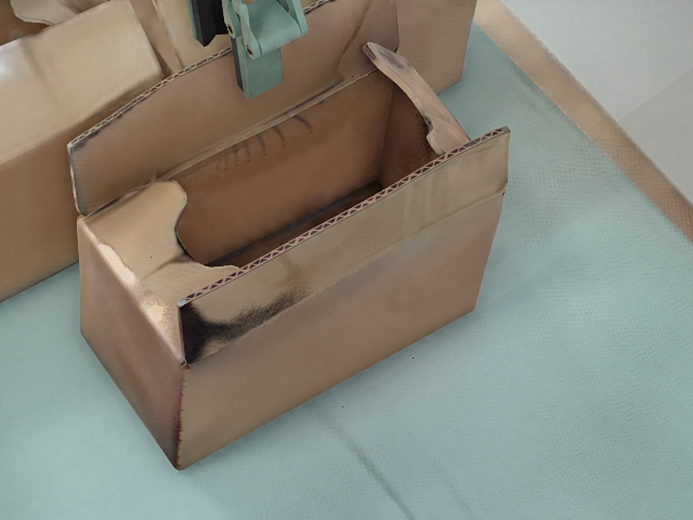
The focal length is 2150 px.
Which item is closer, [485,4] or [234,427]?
[234,427]

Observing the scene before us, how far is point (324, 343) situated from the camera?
1235 millimetres

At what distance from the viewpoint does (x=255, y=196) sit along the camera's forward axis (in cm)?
128.9

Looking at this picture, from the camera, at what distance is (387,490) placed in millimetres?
1267

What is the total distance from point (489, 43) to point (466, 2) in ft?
0.34

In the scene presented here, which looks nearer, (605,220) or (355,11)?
(355,11)

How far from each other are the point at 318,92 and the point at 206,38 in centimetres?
8.0

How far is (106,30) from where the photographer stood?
122.1cm

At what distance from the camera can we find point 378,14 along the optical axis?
4.020 ft

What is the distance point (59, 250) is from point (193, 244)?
3.25 inches

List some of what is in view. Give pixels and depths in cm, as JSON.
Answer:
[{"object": "brown cardboard box", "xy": [319, 288], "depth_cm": 116.9}]

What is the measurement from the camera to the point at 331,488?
1.27m

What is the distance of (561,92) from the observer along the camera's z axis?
1421 mm

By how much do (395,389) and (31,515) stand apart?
0.23 metres

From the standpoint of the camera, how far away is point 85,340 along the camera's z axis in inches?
51.34

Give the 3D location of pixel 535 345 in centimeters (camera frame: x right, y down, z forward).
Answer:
(11.6, 5.2, 132.3)

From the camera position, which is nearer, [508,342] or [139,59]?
[139,59]

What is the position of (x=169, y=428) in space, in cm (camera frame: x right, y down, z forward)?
(-10.1, 9.6, 123.1)
